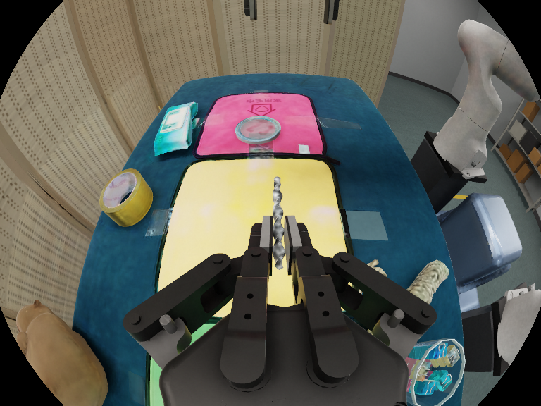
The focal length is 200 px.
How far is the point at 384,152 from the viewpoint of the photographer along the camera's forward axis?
0.405 m

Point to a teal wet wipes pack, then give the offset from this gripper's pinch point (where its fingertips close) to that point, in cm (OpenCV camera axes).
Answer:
(172, 136), offset (-22.0, -16.5, 24.9)

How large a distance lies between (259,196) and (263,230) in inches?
8.62

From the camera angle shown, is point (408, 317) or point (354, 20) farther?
point (354, 20)

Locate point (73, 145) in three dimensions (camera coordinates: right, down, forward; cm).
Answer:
(-77.0, -22.4, 48.4)

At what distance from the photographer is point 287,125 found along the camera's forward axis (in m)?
0.450

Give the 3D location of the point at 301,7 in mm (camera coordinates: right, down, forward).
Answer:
(176, -1099, 728)

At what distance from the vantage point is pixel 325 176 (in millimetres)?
357

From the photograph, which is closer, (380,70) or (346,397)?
(346,397)

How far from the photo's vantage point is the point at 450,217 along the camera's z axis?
1.289 ft

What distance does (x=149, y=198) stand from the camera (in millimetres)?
324

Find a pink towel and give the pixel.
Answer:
(298, 129)

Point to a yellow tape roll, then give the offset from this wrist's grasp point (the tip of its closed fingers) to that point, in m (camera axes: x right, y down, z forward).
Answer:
[135, 201], offset (-0.234, -0.023, 0.151)

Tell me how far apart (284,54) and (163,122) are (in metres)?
0.968

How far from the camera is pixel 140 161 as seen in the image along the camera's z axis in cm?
40.0

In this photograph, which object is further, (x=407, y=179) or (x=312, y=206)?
(x=407, y=179)

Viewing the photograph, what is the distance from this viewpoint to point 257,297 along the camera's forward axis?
0.217 feet

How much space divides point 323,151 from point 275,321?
0.381m

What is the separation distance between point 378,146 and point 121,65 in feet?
4.160

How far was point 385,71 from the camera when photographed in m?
1.062

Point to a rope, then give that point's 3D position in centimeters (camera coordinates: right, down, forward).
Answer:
(428, 280), at (22.4, 11.0, 20.5)
